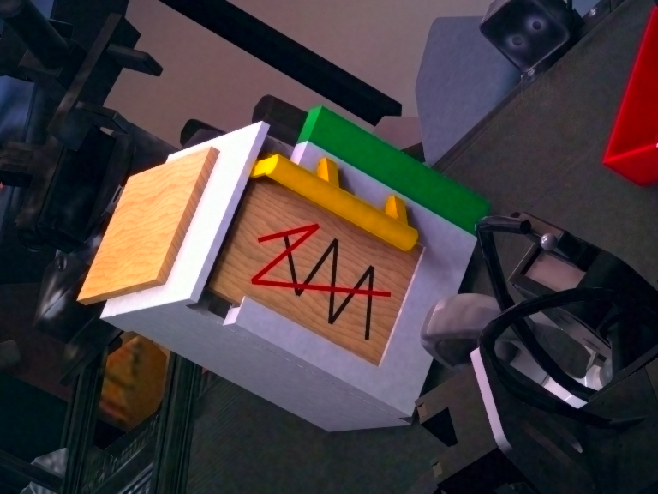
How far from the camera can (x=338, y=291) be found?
1.315 m

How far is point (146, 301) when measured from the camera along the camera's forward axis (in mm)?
1321

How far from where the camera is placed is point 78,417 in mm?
1812

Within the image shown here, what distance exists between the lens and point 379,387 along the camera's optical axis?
4.318ft

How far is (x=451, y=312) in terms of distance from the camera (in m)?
1.084

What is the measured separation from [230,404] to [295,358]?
30.7 cm

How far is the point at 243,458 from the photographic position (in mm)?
1532

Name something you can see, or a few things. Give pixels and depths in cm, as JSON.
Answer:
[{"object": "yellow handle", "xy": [272, 166], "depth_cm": 126.8}, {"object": "wooden panel", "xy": [128, 253], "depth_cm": 136.7}]

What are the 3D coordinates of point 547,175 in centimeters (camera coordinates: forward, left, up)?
(134.6, -13.2, 4.3)

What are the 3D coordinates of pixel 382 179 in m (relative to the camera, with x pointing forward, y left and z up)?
(1.333, -0.032, 0.040)

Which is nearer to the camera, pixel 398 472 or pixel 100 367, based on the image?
pixel 398 472

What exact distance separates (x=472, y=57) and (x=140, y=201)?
24.52 inches

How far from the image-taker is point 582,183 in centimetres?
130.4

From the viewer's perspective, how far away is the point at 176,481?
160.1 centimetres

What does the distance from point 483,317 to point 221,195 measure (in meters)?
0.279

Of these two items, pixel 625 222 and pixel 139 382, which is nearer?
pixel 625 222

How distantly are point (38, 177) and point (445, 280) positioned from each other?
532mm

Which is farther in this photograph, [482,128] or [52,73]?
[52,73]
